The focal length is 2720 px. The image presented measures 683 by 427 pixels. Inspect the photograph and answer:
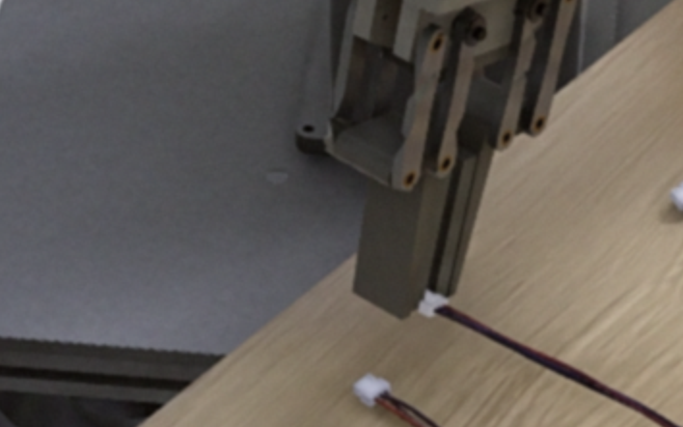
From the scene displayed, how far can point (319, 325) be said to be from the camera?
38.32 inches

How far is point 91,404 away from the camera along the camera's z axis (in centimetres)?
156.4

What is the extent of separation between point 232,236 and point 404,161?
24.63 inches

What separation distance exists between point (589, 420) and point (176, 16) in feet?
2.487

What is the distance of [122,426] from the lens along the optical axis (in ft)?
5.111

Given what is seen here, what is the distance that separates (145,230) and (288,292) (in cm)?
9.4

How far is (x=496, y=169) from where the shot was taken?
3.411ft

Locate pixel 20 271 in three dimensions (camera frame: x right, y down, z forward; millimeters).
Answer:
(-173, 31, 1470)

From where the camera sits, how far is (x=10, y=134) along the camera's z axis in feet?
5.117

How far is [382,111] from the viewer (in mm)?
903

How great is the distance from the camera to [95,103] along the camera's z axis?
1581mm

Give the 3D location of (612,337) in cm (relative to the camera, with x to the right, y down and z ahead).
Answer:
(9.7, 4.4, 96.7)

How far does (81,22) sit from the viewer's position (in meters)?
1.641

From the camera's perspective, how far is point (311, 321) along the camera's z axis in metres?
0.975

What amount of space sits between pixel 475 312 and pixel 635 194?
9.1 centimetres

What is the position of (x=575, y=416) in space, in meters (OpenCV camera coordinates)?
(0.081, 0.070, 0.936)
